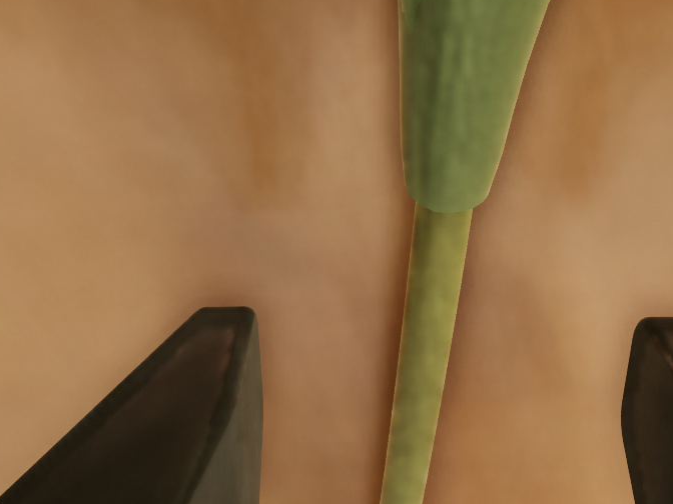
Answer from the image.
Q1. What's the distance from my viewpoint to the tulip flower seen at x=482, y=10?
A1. 5 cm or so.

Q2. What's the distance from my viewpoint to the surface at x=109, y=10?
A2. 7 cm or so.

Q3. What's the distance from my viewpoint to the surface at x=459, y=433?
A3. 10 cm or so.

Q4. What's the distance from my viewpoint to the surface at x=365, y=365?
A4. 9 cm or so.

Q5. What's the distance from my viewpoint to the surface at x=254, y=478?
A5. 7 cm or so.

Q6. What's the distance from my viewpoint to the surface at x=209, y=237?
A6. 8 cm or so.

